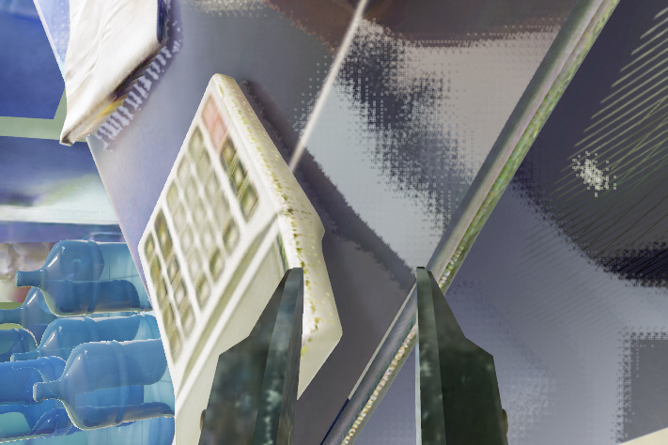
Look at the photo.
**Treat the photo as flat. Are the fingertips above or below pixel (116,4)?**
The fingertips appear below pixel (116,4) in the photo.

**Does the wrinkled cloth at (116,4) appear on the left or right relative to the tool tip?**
Measured against the claw, the wrinkled cloth at (116,4) lies left.

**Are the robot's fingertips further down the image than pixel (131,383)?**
No.

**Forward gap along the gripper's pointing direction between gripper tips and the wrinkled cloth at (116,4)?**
In the pointing direction, the distance still to close between the jaws and the wrinkled cloth at (116,4) is 12.4 inches.

